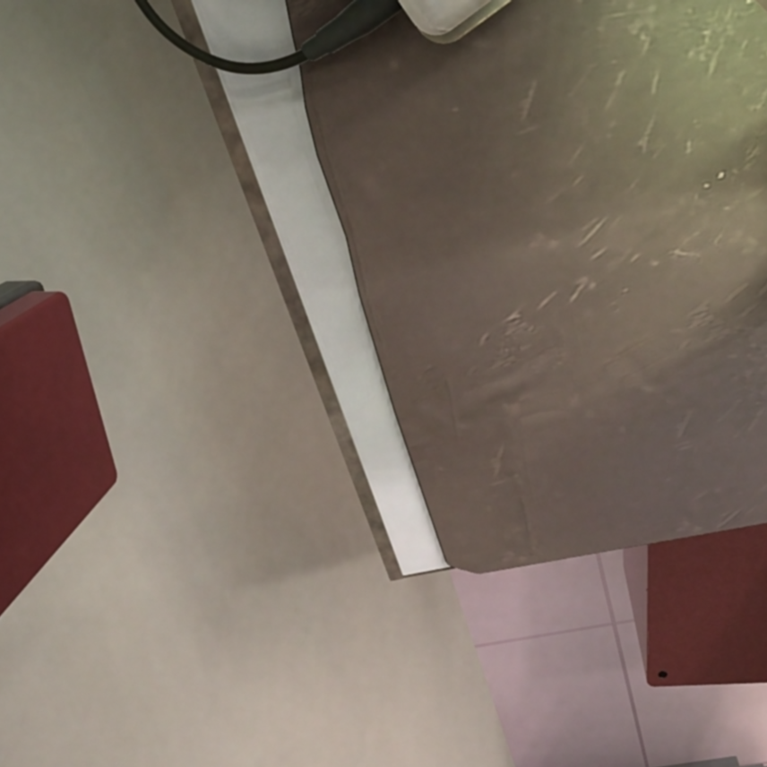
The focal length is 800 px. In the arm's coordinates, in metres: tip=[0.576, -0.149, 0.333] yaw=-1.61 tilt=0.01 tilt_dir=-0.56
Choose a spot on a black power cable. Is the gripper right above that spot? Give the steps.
Black power cable: at (146, 10)
Going straight down, the gripper lands at: (512, 125)
Error right in the picture ≈ -0.117 m
Error up in the picture ≈ 0.040 m
Picture right, in the arm's axes = (cos(yaw), sin(yaw)) = (cos(-1.61), sin(-1.61)) = (-0.039, -0.999)
Picture up, in the arm's axes = (-sin(yaw), cos(yaw)) = (0.999, -0.039)
Move = error right × picture right + error up × picture up = -0.117 × (-0.039, -0.999) + 0.040 × (0.999, -0.039) = (0.045, 0.115) m
New position = tip + move = (0.576, -0.149) + (0.045, 0.115) = (0.621, -0.034) m
Length of the move = √(0.045² + 0.115²) = 0.123 m
Lined up (within 0.02 m)? 0.123 ≥ 0.02, so no
